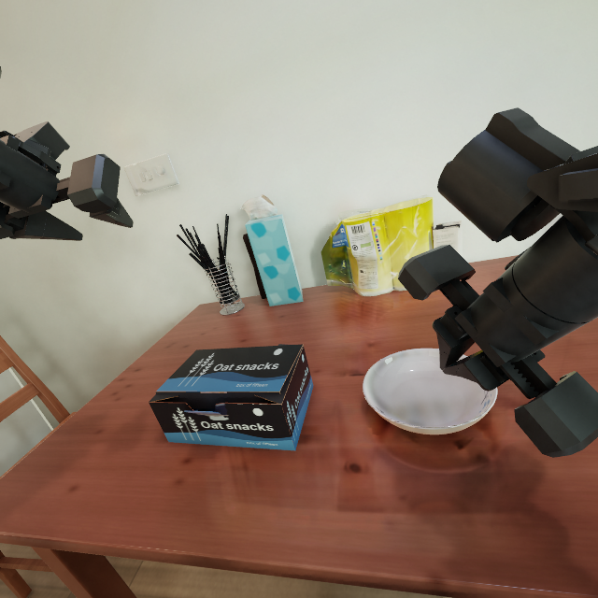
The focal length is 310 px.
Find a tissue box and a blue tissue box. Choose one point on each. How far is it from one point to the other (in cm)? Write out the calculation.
Tissue box: pixel (278, 286), depth ≈ 93.6 cm
Blue tissue box: pixel (271, 228), depth ≈ 86.6 cm
Gap in the image plane ≈ 16.0 cm
Depth gap = 93.6 - 86.6 = 7.0 cm
Straight-line distance = √(gap in the image plane² + depth gap²) = √(16.0² + 7.0²) = 17.5 cm
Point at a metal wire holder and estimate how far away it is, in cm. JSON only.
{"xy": [237, 306], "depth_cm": 103.3}
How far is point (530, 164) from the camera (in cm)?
18.6
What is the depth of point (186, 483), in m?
0.432
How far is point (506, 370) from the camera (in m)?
0.246
